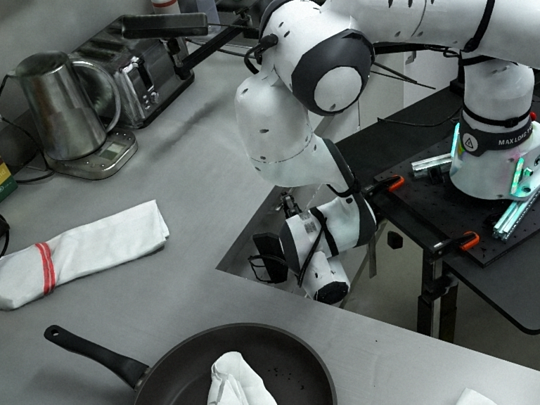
* **more distant: the steel kettle near [57, 100] or the surface at [356, 229]:** The steel kettle near [57, 100]
* **the surface at [52, 382] distance to camera:** 3.4 ft
* **real distance the steel kettle near [57, 100] to the surface at [49, 13]:** 1.0 ft
* **farther from lens, the surface at [453, 294] or the surface at [498, 346]:** The surface at [498, 346]
* **depth at the surface at [74, 211]:** 4.5 ft
* **nearer the camera, the surface at [49, 13] or the surface at [20, 381]:** The surface at [20, 381]
